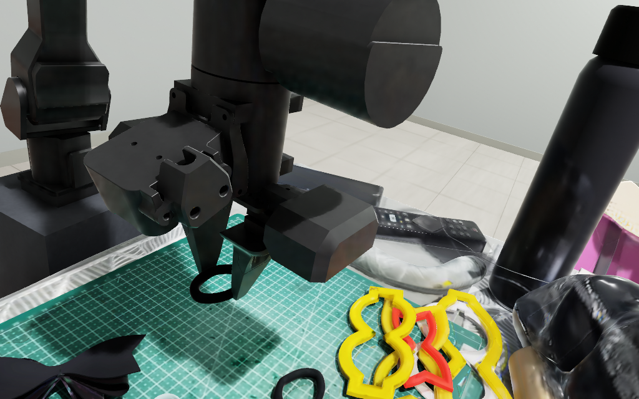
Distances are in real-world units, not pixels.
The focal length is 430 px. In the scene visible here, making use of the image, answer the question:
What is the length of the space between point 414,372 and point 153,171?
0.811 feet

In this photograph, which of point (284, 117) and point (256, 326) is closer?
point (284, 117)

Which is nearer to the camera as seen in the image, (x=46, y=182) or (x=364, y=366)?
(x=364, y=366)

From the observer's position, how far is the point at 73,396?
256mm

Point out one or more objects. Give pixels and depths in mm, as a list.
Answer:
- black hair elastic (208, 296): 290 mm
- long grey roll (473, 269): 445 mm
- black remote control (422, 229): 516 mm
- clear patterned sheet (55, 288): 351 mm

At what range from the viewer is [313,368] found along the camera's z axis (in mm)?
311

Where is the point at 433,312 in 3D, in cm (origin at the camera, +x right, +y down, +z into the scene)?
(10.3, 10.3, 38.9)

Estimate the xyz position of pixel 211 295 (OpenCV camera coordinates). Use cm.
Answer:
(-7.3, 6.5, 29.2)

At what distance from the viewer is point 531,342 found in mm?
336

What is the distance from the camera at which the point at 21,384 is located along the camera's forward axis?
0.25 metres

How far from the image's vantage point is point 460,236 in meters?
0.52

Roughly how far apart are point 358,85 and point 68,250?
0.41 meters

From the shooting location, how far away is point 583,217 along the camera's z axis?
1.220 feet

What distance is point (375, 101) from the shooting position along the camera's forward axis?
0.560 feet

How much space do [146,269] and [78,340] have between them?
91 mm

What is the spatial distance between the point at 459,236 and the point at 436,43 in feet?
1.19

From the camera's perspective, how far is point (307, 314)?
372 mm

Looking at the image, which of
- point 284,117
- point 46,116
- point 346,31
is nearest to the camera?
point 346,31
